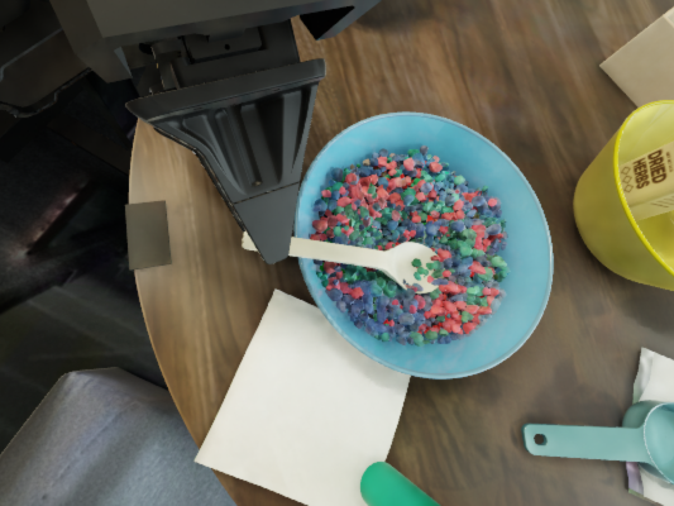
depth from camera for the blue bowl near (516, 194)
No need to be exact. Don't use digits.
Twenty-four centimetres.

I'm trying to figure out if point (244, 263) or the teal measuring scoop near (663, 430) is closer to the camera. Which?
Point (244, 263).

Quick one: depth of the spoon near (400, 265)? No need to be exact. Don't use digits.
Twenty-three centimetres.

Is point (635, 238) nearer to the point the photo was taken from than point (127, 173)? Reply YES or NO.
YES.

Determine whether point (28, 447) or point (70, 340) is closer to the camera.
Point (28, 447).

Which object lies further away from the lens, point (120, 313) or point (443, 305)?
Point (120, 313).

